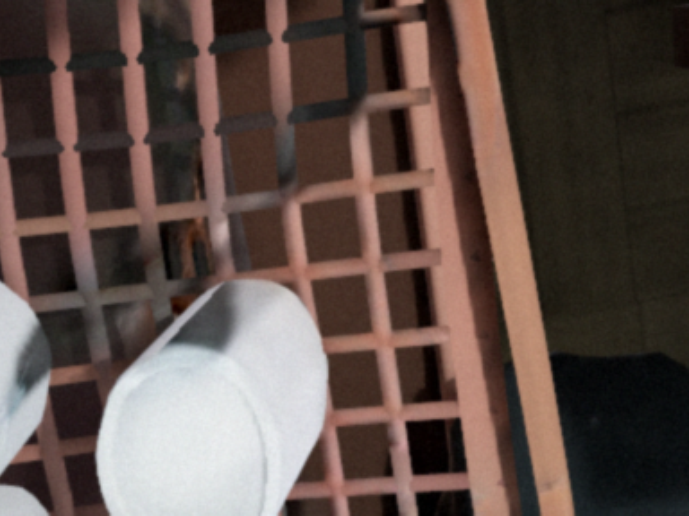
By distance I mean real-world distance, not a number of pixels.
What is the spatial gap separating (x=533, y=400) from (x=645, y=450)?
0.14 meters

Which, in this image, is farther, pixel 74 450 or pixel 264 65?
pixel 264 65

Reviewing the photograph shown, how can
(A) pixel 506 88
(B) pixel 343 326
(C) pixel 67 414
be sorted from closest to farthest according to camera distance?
(C) pixel 67 414
(B) pixel 343 326
(A) pixel 506 88

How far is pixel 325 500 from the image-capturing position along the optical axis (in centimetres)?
42.6

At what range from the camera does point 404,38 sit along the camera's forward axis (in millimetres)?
356

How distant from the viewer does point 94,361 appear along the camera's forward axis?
241mm

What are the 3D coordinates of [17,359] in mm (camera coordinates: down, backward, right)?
(25, -220, -80)

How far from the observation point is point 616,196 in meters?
0.56

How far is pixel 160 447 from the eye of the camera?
0.659 feet

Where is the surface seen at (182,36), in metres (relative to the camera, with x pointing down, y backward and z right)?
(-0.065, -0.268, -0.048)

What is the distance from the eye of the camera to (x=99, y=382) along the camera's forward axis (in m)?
0.24

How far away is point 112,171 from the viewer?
0.24m

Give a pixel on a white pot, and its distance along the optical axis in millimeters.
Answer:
(262, 412), 198 millimeters

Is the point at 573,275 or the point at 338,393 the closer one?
the point at 338,393

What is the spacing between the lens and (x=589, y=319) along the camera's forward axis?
584 mm

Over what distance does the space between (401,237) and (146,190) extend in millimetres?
181

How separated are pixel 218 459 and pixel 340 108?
0.285 ft

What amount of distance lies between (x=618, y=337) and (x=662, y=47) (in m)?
0.18
